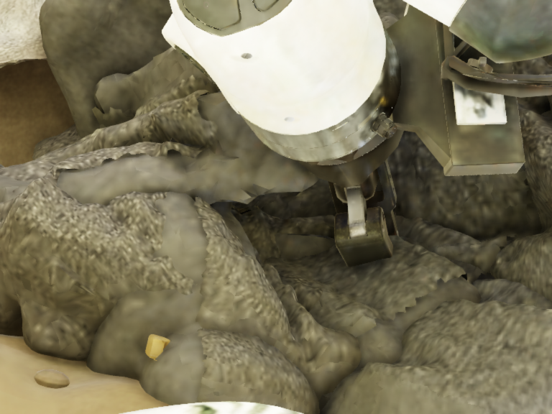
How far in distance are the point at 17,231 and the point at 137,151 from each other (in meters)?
0.079

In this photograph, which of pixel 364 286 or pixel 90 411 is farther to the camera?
pixel 364 286

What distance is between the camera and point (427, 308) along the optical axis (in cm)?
107.4

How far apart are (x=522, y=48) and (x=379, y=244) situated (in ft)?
0.679

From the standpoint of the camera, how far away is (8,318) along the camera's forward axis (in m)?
1.103

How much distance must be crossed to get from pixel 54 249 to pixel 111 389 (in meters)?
0.082

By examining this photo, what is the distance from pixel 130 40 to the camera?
3.936ft

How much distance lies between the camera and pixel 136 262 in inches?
40.66

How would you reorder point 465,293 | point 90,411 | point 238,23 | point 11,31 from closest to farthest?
point 238,23, point 90,411, point 465,293, point 11,31

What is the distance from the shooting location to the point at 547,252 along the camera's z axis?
106.0 centimetres

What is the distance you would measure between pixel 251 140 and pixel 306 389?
0.141 meters

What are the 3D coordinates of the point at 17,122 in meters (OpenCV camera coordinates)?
(-0.170, -0.056, 1.289)

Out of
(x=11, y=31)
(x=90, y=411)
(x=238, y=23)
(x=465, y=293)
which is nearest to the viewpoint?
(x=238, y=23)

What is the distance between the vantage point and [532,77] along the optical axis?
100.2 cm

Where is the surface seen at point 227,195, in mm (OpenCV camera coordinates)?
(-27, -6, 1073)

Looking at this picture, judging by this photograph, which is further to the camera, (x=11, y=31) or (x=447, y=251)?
(x=11, y=31)

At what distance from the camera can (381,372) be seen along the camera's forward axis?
1028 mm

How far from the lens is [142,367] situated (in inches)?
41.12

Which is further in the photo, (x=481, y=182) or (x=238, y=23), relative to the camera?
(x=481, y=182)

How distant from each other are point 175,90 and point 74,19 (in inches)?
3.59

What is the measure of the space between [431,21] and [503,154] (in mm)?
82

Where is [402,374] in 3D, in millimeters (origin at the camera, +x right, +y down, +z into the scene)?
(66, 87, 1020)

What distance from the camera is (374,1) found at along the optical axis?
1.255 meters
